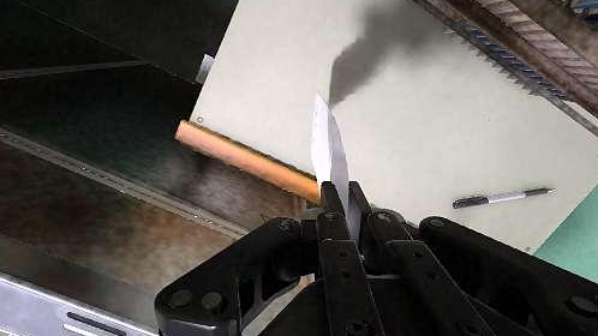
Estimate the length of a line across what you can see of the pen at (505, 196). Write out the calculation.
Real span ≈ 15.6 cm
Opposite edges: (452, 205), (554, 189)
Apparent span = sqrt((554 - 452)^2 + (205 - 189)^2) = 103 px
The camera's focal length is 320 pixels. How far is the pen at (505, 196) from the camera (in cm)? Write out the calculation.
Distance from the camera = focal length * real span / apparent span = 320 * 15.6 / 103 = 48.5 cm
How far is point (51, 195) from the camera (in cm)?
35.5
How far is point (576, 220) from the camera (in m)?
1.402
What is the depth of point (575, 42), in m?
0.225
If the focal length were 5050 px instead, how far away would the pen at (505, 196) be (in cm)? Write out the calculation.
Distance from the camera = focal length * real span / apparent span = 5050 * 15.6 / 103 = 764.9 cm
